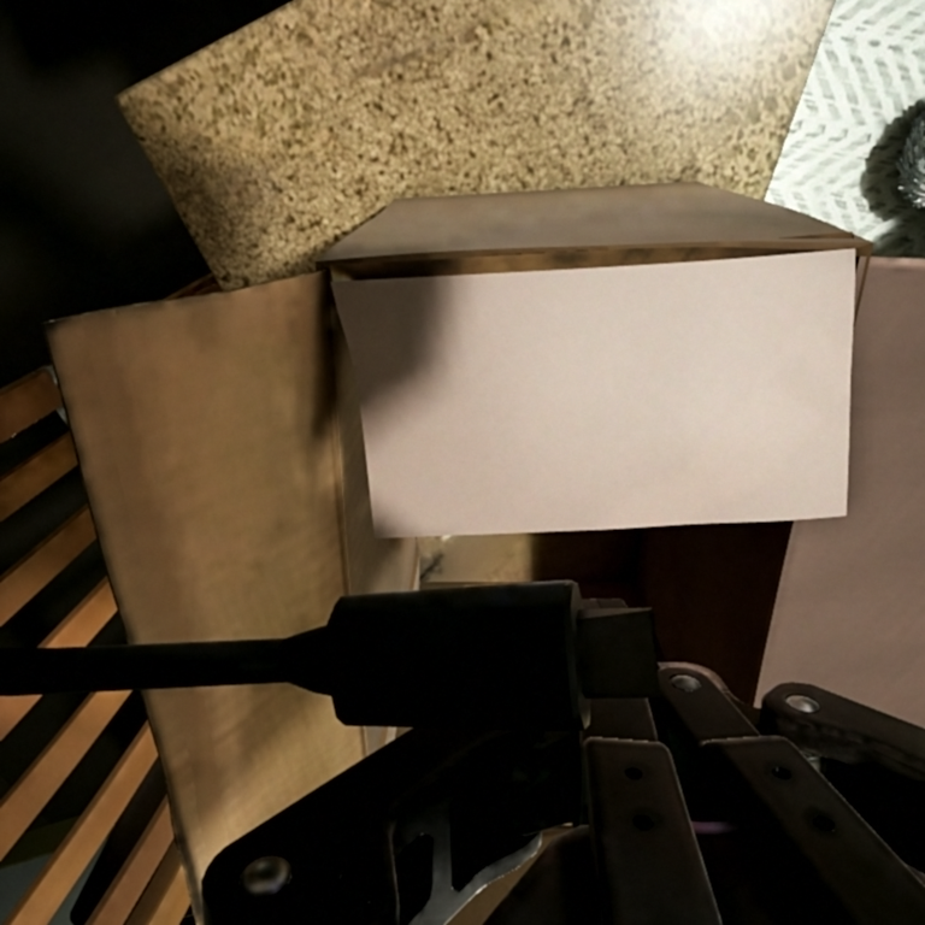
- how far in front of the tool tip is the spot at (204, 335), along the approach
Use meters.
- Around 0.022 m.
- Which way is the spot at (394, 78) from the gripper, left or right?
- Left.
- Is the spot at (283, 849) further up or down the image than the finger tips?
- Down.
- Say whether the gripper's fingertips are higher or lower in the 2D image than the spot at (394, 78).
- Lower.
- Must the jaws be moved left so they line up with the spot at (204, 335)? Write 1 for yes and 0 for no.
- 1
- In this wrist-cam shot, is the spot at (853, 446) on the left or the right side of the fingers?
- Right.
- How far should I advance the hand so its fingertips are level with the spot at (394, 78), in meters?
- Around 0.221 m.
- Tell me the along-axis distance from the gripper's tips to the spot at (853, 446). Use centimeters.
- Around 5.8 cm.
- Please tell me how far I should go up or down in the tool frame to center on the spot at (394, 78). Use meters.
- 0.189 m up.
